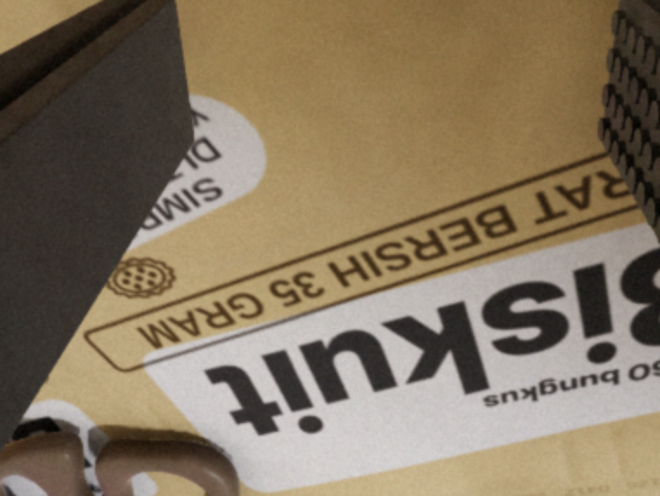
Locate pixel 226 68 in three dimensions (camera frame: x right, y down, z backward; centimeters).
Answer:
(-2.0, -3.4, -14.8)

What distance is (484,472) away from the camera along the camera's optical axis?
0.736 feet

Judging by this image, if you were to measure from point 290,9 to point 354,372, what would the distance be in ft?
0.329

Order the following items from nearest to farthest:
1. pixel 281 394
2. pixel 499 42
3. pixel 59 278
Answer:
1. pixel 59 278
2. pixel 499 42
3. pixel 281 394

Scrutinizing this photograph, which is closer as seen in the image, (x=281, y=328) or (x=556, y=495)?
(x=281, y=328)

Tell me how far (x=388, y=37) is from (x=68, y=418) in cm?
15.5

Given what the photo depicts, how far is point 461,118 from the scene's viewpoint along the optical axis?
148 millimetres

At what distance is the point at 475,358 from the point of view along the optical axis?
0.194 m

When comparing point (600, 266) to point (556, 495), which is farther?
point (556, 495)

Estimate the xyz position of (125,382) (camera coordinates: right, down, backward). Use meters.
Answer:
(-0.056, 0.037, -0.218)

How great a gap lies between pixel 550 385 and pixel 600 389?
13 mm

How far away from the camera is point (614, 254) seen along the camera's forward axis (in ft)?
0.546

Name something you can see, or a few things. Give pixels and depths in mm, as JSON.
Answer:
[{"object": "brown scissors", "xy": [59, 474], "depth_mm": 231}]

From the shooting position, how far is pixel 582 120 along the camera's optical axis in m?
0.144

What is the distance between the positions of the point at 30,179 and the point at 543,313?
0.141 meters

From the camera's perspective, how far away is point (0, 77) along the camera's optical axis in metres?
0.069

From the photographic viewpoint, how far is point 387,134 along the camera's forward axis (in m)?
0.153

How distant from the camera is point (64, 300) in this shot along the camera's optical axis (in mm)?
69
